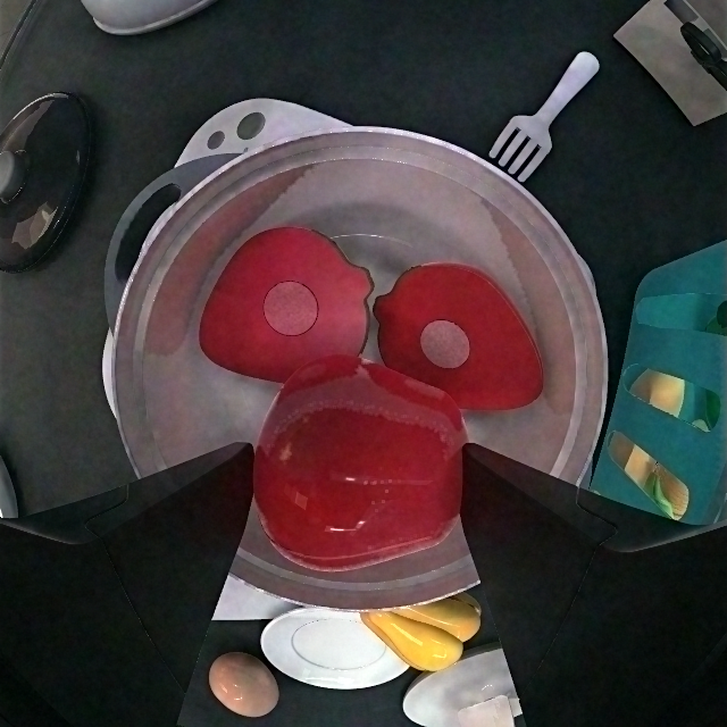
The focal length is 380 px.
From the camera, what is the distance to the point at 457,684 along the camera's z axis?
0.200 metres

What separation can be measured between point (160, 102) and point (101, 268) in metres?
0.093

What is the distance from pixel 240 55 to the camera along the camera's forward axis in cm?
14.1

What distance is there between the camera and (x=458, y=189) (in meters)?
0.078

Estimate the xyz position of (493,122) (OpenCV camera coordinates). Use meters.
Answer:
(0.062, -0.114, 0.147)

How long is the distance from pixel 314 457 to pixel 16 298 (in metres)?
0.234

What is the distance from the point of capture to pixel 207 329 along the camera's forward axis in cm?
10.5

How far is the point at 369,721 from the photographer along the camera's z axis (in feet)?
0.734

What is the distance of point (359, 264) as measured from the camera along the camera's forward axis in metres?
0.124

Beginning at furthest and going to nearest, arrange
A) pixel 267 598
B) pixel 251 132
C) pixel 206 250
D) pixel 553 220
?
pixel 267 598 → pixel 251 132 → pixel 206 250 → pixel 553 220

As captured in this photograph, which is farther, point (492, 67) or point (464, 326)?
point (492, 67)

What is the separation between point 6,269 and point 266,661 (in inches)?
12.29

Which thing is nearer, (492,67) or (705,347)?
(705,347)

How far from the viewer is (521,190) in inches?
2.64

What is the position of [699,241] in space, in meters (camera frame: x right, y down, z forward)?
(0.198, -0.072, 0.153)

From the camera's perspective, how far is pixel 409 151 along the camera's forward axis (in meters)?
0.073

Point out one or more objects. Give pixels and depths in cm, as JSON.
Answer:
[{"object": "white fork", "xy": [586, 61], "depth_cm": 12.9}, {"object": "egg", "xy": [236, 679], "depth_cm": 17.1}, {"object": "red fruit", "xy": [378, 445], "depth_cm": 7.4}]

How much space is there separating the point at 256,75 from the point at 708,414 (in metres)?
0.310
